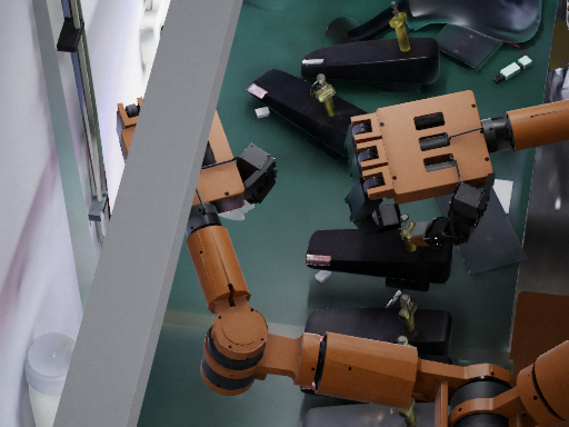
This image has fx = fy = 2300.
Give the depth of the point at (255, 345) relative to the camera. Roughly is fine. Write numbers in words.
Two hundred fifty-eight centimetres.
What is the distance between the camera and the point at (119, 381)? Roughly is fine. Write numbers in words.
One hundred ninety centimetres.
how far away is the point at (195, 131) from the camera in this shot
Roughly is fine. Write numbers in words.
Two hundred seven centimetres.
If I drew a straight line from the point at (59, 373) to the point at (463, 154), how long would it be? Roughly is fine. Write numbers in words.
Fifty-seven centimetres.
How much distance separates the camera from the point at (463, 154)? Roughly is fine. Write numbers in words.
Two hundred eighty-two centimetres.
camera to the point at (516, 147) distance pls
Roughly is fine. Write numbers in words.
Two hundred eighty-three centimetres.
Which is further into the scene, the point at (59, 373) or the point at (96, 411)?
The point at (59, 373).
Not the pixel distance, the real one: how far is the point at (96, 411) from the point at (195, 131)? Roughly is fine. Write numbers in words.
Thirty-one centimetres.
